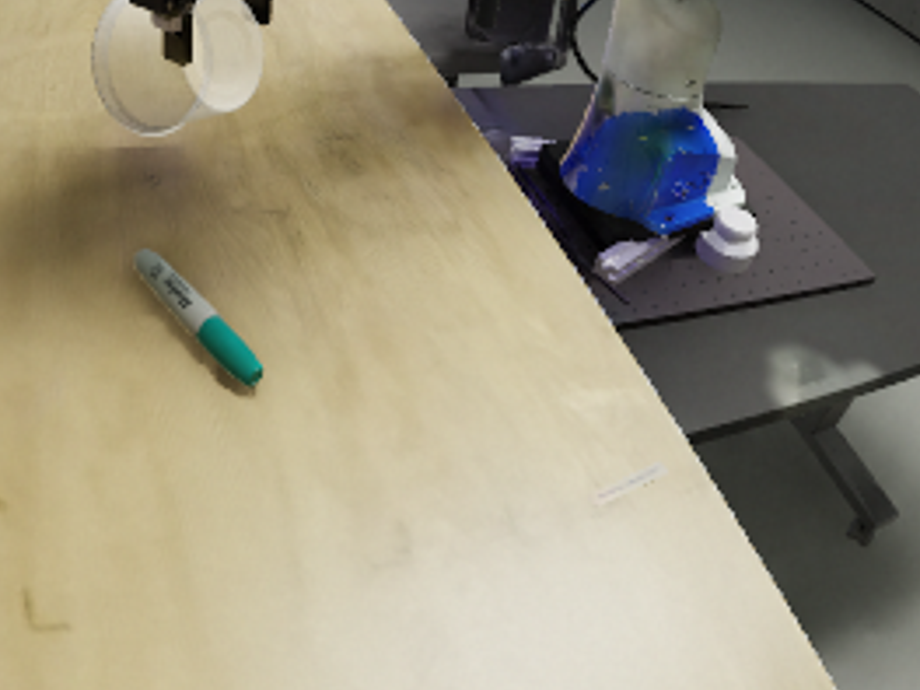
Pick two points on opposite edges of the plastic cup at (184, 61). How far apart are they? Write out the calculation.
Actual size ≈ 12.3 cm
Edges: (90, 61), (262, 61)
Size in pixels = 262 − 90 = 172 px
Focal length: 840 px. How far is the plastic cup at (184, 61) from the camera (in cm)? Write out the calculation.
Distance from the camera = focal length × actual size ÷ size in pixels = 840 × 12.3 ÷ 172 = 60.1 cm
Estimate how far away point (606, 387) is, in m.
0.523
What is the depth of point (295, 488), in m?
0.444
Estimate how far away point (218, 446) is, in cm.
46.0
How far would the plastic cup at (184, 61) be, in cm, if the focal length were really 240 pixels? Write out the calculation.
Distance from the camera = focal length × actual size ÷ size in pixels = 240 × 12.3 ÷ 172 = 17.2 cm
